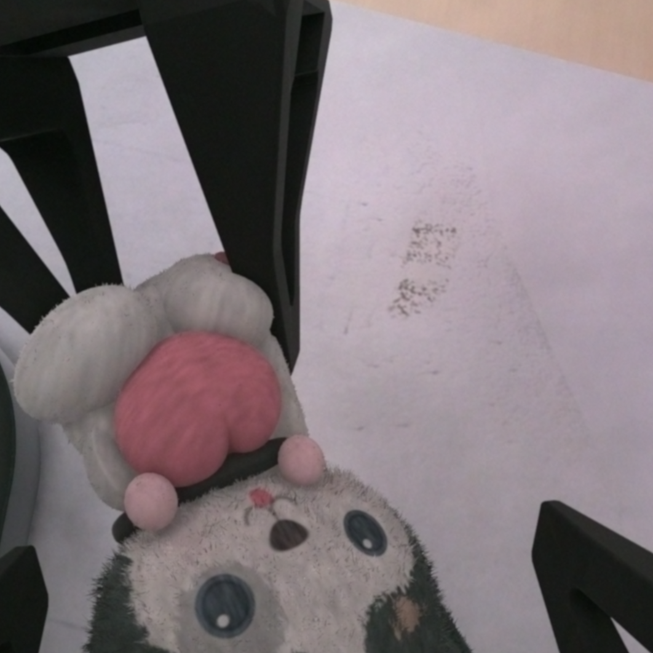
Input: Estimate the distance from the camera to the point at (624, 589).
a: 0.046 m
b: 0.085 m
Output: b
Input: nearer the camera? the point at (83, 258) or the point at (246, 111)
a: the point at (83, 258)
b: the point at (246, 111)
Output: b
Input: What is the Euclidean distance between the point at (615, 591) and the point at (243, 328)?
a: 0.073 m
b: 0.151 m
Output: a
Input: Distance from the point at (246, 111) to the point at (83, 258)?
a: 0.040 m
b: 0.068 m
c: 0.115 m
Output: b
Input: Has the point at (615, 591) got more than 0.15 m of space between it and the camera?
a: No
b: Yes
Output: a
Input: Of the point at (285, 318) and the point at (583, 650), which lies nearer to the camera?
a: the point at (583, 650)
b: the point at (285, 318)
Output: a
